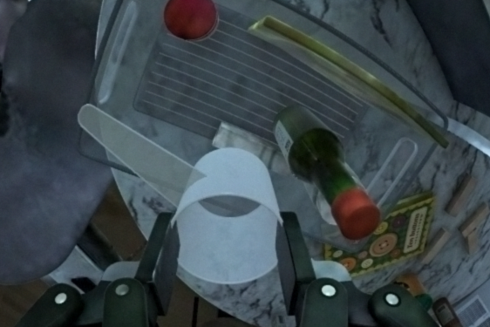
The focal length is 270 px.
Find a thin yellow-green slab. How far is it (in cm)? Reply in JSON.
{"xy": [324, 56], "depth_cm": 11.8}
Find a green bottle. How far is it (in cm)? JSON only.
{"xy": [305, 145], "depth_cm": 19.9}
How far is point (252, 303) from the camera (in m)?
0.461
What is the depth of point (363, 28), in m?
0.236
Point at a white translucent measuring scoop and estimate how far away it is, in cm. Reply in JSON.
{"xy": [226, 223], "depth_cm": 15.4}
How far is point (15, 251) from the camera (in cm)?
40.6
